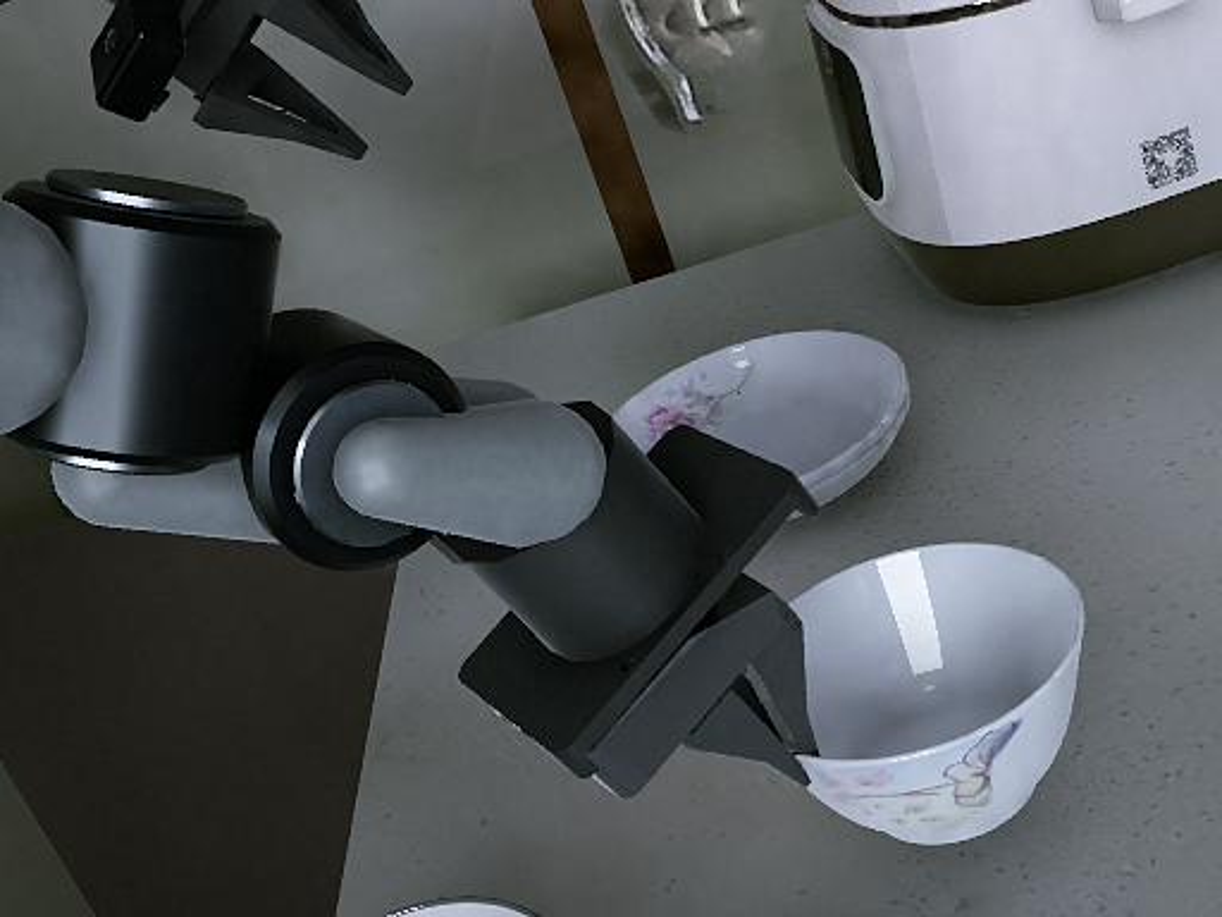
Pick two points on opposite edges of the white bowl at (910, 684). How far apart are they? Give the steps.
Physical size ≈ 10.3 cm
Opposite edges: (935, 544), (940, 842)
Size in the image = sqrt((940 - 935)^2 + (842 - 544)^2) = 298 px
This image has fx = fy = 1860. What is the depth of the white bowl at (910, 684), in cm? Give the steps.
Depth = focal length * physical size / size in the image = 1860 * 10.3 / 298 = 64.3 cm
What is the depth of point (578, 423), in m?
0.48
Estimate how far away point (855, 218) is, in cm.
110.8
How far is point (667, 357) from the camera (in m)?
1.03
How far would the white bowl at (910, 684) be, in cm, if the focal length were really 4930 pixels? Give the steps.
Depth = focal length * physical size / size in the image = 4930 * 10.3 / 298 = 170.4 cm
